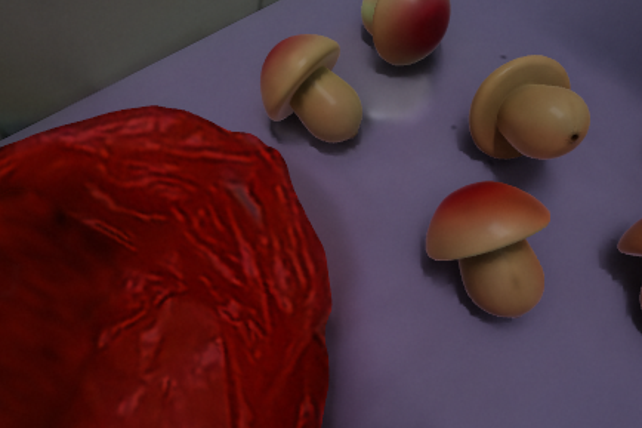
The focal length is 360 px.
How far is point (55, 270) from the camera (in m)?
0.23
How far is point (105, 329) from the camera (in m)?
0.21
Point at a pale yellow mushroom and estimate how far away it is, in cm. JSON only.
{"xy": [509, 102], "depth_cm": 22.1}
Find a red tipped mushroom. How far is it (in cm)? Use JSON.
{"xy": [403, 18], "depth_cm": 24.7}
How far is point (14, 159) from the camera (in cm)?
20.1
